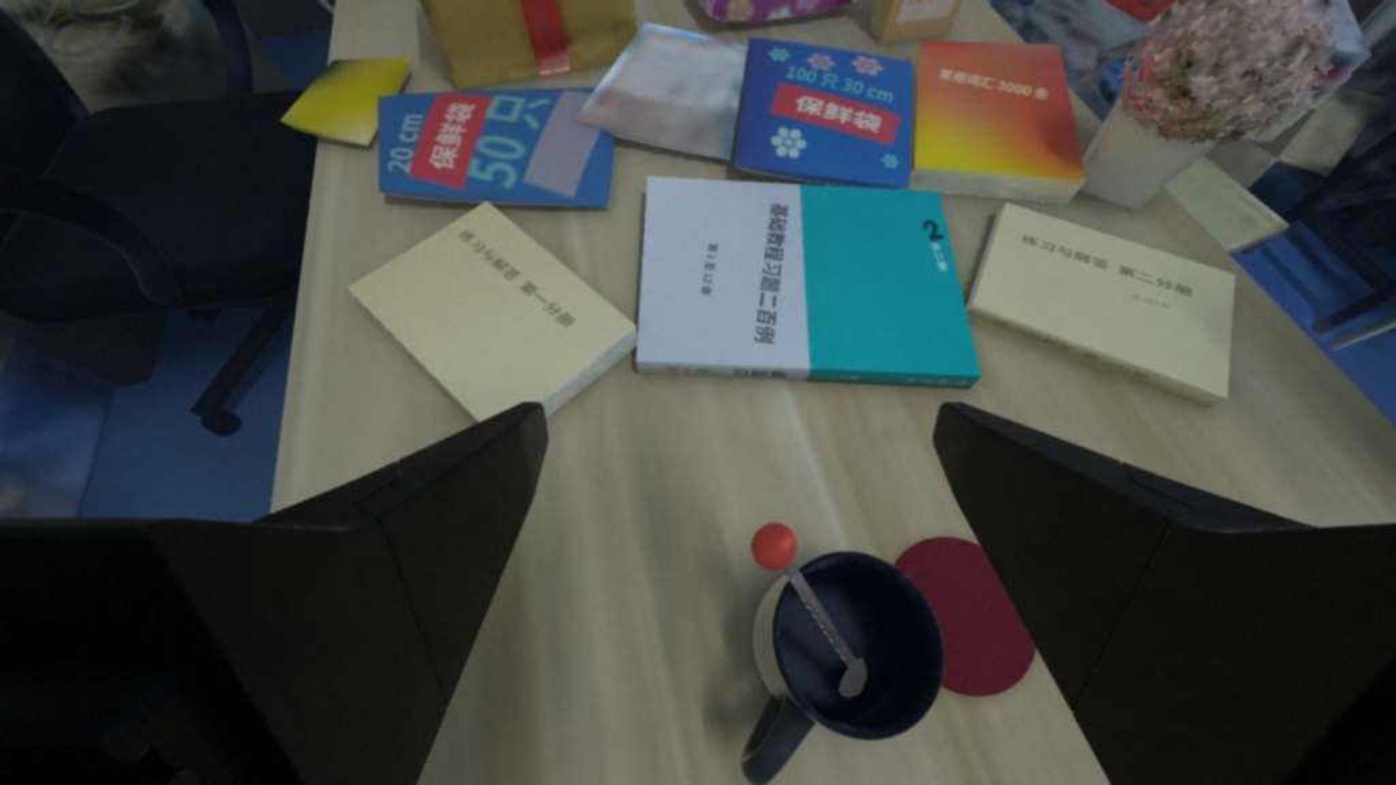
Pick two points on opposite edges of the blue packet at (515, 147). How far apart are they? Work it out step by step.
Physical size ≈ 22.0 cm
Edge pixels: (378, 147), (614, 147)
Size in the image = 614 - 378 = 236 px
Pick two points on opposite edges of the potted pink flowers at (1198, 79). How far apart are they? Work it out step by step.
Physical size ≈ 11.1 cm
Edge pixels: (1160, 13), (1234, 140)
Size in the image = sqrt((1234 - 1160)^2 + (140 - 13)^2) = 147 px
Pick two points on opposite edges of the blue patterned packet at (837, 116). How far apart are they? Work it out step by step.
Physical size ≈ 16.7 cm
Edge pixels: (741, 105), (911, 125)
Size in the image = sqrt((911 - 741)^2 + (125 - 105)^2) = 171 px
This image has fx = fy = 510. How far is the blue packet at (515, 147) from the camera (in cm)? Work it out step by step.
Depth = focal length * physical size / size in the image = 510 * 22.0 / 236 = 47.5 cm
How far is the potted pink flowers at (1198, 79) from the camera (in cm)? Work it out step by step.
Depth = focal length * physical size / size in the image = 510 * 11.1 / 147 = 38.5 cm
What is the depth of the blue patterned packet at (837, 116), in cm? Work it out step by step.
Depth = focal length * physical size / size in the image = 510 * 16.7 / 171 = 49.8 cm
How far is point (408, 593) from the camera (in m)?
0.068
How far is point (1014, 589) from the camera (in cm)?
8.9
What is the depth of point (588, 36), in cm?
55.3
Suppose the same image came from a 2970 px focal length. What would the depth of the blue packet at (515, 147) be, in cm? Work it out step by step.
Depth = focal length * physical size / size in the image = 2970 * 22.0 / 236 = 276.9 cm
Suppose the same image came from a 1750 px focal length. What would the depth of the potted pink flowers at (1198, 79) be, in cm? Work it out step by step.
Depth = focal length * physical size / size in the image = 1750 * 11.1 / 147 = 132.1 cm
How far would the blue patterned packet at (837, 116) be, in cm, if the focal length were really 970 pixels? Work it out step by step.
Depth = focal length * physical size / size in the image = 970 * 16.7 / 171 = 94.7 cm
